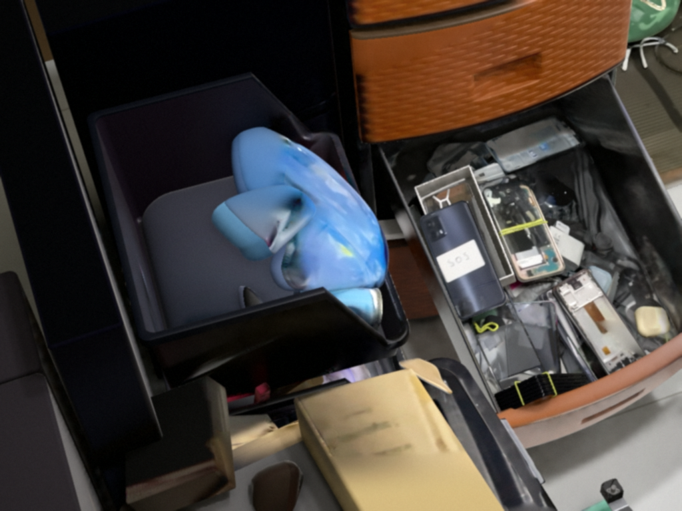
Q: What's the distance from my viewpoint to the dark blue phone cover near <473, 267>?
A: 2.20 meters
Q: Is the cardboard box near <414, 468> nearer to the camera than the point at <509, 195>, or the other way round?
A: The cardboard box near <414, 468>
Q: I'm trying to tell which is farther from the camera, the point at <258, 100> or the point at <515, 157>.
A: The point at <515, 157>
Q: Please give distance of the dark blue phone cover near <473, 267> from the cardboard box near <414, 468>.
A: 0.55 meters
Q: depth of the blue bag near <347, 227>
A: 1.96 meters
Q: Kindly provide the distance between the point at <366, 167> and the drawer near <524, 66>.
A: 0.29 meters
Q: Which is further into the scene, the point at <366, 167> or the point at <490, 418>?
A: The point at <366, 167>
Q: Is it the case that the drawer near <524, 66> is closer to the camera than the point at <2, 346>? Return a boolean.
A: False
